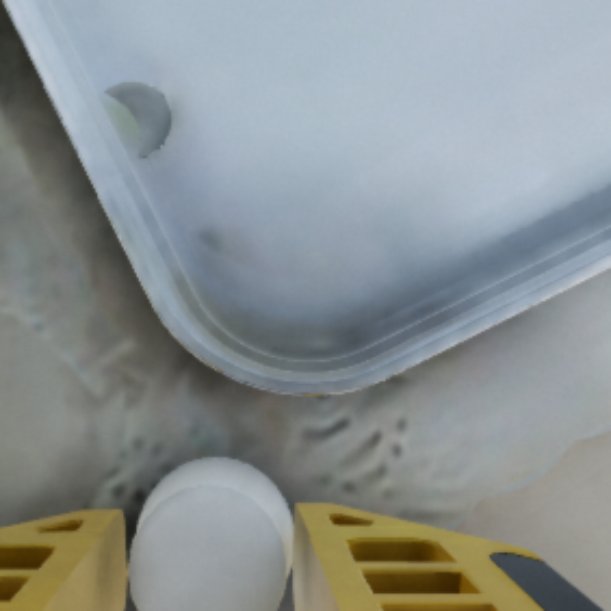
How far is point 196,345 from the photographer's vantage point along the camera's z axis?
0.440 ft

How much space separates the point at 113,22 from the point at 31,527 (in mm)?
83

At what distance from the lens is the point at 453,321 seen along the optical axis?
0.143 meters

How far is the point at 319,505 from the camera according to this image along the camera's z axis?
13.8 centimetres

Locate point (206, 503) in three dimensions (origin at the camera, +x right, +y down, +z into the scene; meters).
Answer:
(-0.013, 0.025, 0.126)

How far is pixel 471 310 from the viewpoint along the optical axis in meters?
0.145

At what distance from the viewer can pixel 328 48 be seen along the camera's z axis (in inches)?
6.29

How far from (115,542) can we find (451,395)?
0.192 ft

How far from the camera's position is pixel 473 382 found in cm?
16.0

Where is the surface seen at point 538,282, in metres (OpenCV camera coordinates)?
(0.034, -0.004, 0.142)

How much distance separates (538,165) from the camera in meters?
0.161

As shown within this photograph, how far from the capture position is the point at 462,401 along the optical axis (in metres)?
0.160

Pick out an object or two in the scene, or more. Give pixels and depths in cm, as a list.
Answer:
- white hollow cylinder (178, 586): 12.5 cm
